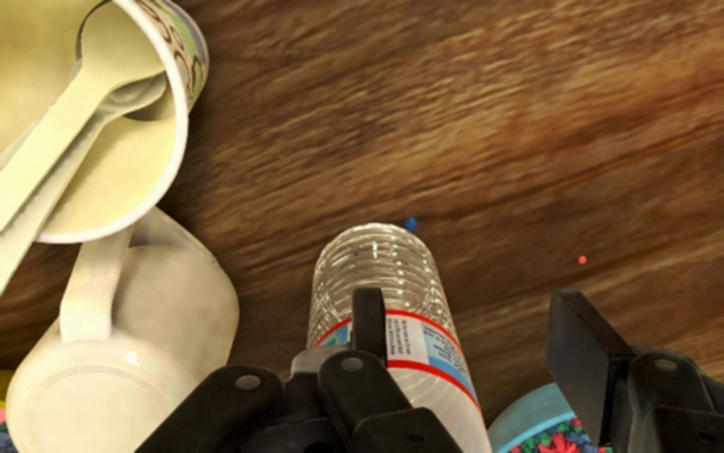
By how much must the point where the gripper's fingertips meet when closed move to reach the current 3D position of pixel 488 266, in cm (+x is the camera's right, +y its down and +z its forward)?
(4.0, -0.2, 18.1)

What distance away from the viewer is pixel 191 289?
31.1cm

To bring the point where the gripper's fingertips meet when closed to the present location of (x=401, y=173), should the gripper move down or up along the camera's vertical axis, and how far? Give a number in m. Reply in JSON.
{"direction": "up", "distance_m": 0.049}

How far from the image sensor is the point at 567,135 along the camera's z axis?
329mm

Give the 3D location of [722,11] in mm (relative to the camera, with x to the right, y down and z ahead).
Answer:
(165, -98, 310)

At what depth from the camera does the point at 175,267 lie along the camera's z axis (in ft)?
1.048

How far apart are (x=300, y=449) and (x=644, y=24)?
0.896ft

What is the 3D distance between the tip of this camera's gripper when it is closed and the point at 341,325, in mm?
84

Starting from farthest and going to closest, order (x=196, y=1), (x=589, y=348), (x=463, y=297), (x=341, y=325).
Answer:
1. (x=463, y=297)
2. (x=196, y=1)
3. (x=341, y=325)
4. (x=589, y=348)

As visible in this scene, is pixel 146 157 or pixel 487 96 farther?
pixel 487 96

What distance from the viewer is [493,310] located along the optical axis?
36.2 centimetres

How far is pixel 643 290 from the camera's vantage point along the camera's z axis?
36.0 centimetres

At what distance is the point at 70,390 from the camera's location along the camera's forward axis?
25.8cm

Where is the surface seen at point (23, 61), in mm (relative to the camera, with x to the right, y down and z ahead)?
(-133, -64, 264)

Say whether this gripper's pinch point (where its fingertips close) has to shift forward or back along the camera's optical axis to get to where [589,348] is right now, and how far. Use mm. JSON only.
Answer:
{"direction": "back", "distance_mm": 30}

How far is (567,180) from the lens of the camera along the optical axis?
33.7 cm

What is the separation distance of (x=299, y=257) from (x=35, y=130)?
15.1 centimetres

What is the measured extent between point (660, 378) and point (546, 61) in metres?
0.225

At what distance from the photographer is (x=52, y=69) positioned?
0.936ft

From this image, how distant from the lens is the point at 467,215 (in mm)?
343

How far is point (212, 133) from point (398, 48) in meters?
0.097

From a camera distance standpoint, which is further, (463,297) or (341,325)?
(463,297)

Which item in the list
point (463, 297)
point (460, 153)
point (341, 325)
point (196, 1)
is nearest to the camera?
point (341, 325)

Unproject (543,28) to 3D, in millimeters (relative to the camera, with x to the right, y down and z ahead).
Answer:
(83, -91, 311)

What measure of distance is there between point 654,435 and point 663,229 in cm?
27.4

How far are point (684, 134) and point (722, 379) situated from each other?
14.9 cm

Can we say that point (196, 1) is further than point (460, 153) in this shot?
No
